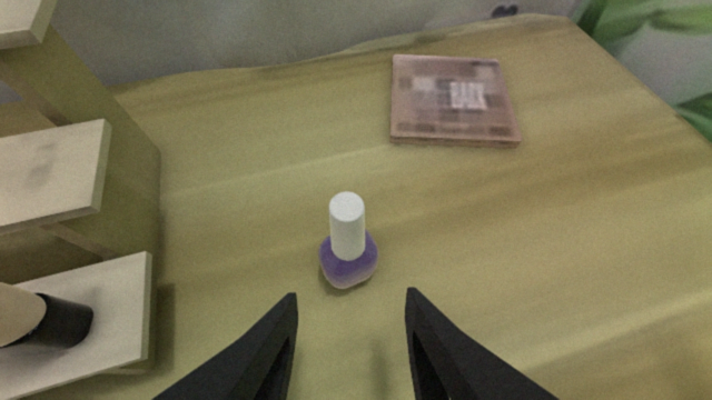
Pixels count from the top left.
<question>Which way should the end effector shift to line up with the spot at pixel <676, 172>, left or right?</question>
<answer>right</answer>
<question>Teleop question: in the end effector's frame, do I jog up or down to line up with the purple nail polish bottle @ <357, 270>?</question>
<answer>down</answer>
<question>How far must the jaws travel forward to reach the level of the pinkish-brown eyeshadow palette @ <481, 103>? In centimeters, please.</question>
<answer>17.2 cm</answer>
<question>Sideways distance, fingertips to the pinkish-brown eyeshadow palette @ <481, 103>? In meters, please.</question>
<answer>0.105 m right</answer>
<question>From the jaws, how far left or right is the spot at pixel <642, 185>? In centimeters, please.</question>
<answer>21.1 cm right</answer>
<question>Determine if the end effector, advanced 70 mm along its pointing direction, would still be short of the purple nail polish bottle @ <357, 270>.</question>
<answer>no</answer>
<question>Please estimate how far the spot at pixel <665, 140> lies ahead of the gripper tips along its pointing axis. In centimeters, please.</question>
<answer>15.3 cm</answer>
